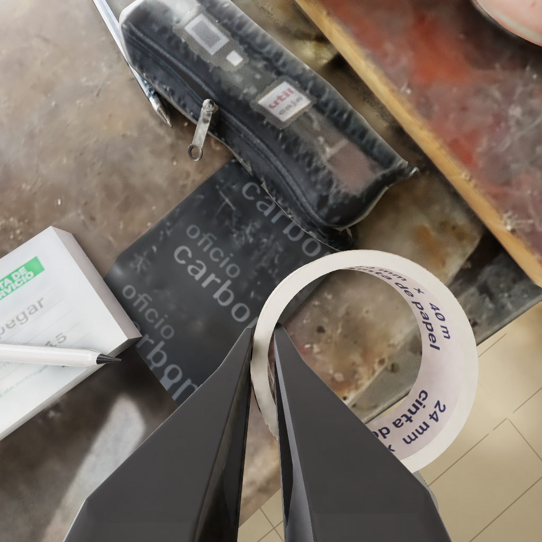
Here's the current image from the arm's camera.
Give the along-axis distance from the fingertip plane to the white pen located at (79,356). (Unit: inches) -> approx. 0.5 in
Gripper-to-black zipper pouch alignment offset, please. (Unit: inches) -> 0.0 in left, then 3.9 in up
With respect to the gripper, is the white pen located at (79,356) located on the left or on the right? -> left
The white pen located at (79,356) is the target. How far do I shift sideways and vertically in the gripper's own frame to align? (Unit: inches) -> 4.2 in left, then 1.1 in down
